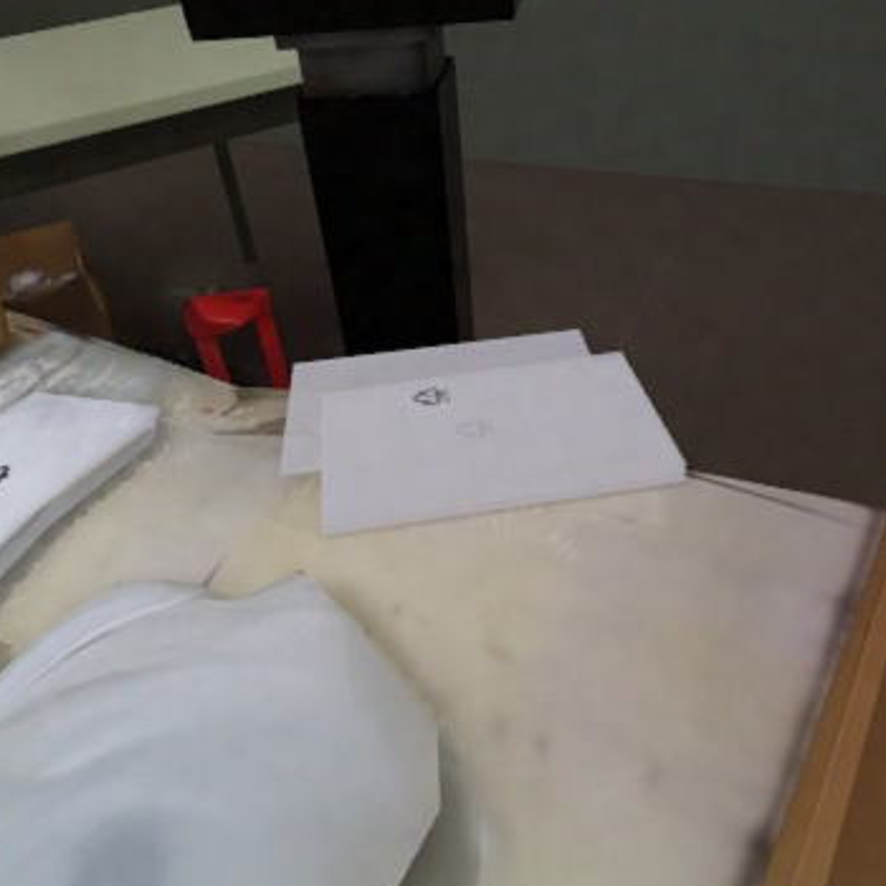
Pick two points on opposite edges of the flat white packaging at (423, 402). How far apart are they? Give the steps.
Real size ≈ 18.6 cm
Edges: (286, 419), (602, 381)
Size in the image = √((602 - 286)² + (419 - 381)²) = 318 px
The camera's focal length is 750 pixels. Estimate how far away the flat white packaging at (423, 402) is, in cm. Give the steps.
Distance from the camera = focal length × real size / size in the image = 750 × 18.6 / 318 = 43.9 cm
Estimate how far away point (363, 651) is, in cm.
28.3
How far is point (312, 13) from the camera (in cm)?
64.0
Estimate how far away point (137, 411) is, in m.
0.45
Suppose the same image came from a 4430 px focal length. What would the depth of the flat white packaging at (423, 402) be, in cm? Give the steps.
Distance from the camera = focal length × real size / size in the image = 4430 × 18.6 / 318 = 259.1 cm
